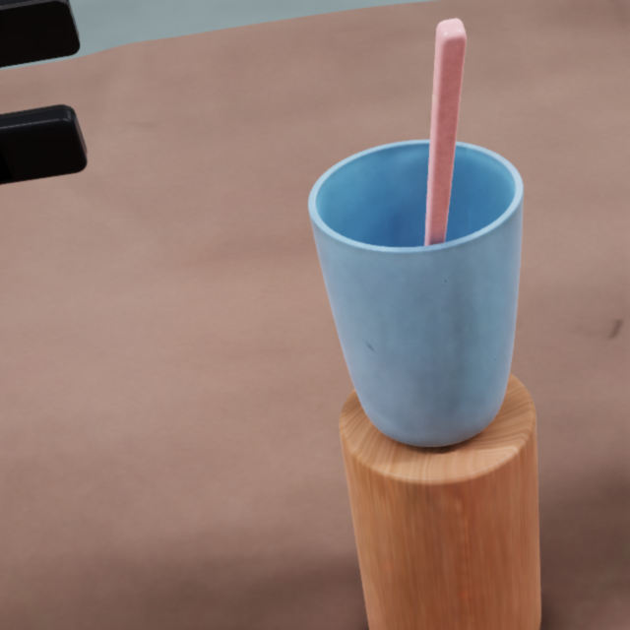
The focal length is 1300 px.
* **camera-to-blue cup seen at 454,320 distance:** 47 cm.
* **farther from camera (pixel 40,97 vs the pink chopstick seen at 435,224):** Pixel 40,97.
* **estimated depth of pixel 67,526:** 70 cm.
